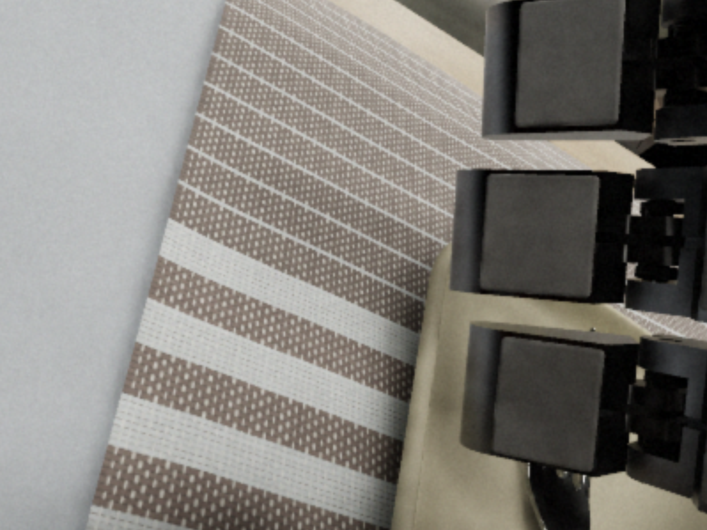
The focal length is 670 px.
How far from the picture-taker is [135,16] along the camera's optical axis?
18.9 cm

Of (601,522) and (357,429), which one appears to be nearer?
(357,429)

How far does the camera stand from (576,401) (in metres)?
0.15

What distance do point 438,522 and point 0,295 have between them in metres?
0.11

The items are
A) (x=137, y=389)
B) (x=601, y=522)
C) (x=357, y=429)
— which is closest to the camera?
(x=137, y=389)

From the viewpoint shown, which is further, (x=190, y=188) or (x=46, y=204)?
(x=190, y=188)

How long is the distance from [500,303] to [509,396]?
0.221 ft

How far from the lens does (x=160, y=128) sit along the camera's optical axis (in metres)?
0.18

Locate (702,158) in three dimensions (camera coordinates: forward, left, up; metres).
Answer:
(1.487, -0.721, 0.222)

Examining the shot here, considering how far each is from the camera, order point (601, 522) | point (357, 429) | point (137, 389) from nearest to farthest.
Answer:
point (137, 389), point (357, 429), point (601, 522)

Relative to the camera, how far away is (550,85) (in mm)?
145

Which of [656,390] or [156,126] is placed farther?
[156,126]

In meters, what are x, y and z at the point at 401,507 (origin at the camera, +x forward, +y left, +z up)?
(0.144, -0.010, -0.052)

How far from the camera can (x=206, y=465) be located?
0.14m

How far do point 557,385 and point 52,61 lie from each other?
5.70 inches

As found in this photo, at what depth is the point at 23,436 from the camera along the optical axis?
0.12m

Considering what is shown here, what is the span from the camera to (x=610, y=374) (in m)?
0.15

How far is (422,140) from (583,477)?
0.389ft

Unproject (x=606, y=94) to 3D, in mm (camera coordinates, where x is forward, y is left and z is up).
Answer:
(142, -51, 34)

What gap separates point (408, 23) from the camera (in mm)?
323

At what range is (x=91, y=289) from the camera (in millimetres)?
143

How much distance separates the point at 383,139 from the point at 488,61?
0.07m

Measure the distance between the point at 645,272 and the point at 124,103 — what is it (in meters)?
0.13
